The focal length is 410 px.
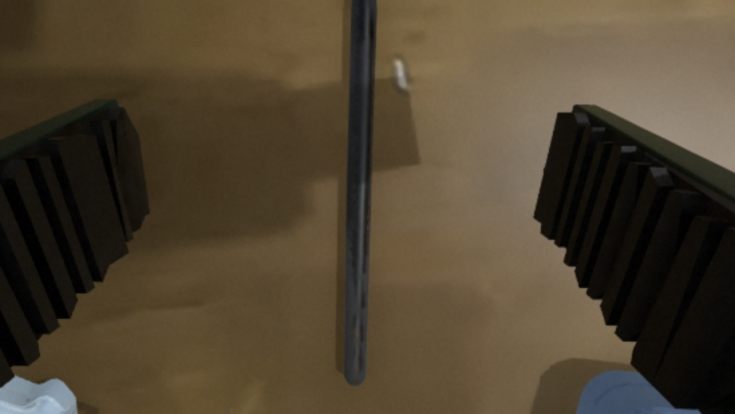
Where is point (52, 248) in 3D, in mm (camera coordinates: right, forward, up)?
(-43, 55, -5)

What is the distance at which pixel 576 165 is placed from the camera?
0.070 metres

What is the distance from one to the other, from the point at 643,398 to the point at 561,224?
3.28 inches

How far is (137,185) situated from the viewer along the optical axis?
0.259 ft

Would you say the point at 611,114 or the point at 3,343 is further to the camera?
the point at 611,114

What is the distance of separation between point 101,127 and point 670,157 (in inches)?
3.29

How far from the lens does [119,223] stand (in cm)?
7.0

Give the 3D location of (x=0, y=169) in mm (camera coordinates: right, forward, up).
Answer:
(-45, 48, 5)

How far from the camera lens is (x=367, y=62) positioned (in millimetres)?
108

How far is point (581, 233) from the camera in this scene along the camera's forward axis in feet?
0.228

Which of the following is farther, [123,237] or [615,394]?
[615,394]

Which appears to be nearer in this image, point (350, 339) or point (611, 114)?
point (611, 114)

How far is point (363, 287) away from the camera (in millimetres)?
124

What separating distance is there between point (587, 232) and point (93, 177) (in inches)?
3.09

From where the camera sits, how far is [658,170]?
0.172 ft

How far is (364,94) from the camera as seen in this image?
10.9 cm
